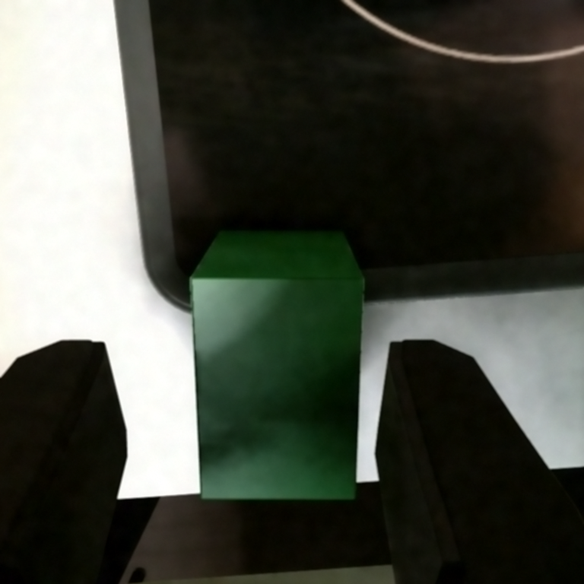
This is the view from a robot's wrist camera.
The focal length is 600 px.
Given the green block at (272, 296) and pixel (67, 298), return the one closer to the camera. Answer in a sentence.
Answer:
Of the two, the green block at (272, 296) and pixel (67, 298), the one nearest the camera is the green block at (272, 296).
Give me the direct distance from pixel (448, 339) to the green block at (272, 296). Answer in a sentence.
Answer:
From pixel (448, 339) to the green block at (272, 296) it is 5.8cm.
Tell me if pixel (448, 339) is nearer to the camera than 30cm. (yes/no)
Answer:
Yes.
